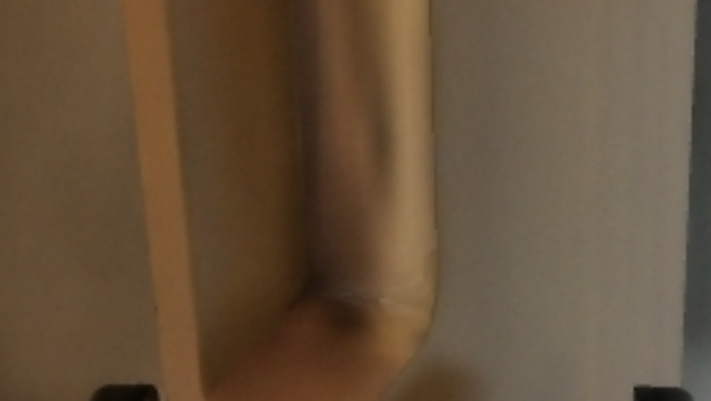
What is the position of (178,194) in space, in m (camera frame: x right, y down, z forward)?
(-0.012, 0.000, 0.118)

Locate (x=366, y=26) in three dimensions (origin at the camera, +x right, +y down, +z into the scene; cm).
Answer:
(0.1, -1.4, 13.2)

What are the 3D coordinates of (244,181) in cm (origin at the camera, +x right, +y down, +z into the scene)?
(-0.8, -0.1, 12.7)

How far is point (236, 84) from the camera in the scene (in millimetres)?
124

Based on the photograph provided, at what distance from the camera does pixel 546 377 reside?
0.181 m

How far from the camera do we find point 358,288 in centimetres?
14.1

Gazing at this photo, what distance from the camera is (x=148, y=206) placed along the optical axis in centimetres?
11.9

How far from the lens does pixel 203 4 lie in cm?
11.8

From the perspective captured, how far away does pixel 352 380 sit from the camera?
13.0 centimetres

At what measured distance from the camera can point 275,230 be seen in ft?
0.437

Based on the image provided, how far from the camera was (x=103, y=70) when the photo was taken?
236 mm

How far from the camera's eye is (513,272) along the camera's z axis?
0.164 metres

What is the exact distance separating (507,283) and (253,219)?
4.1 centimetres
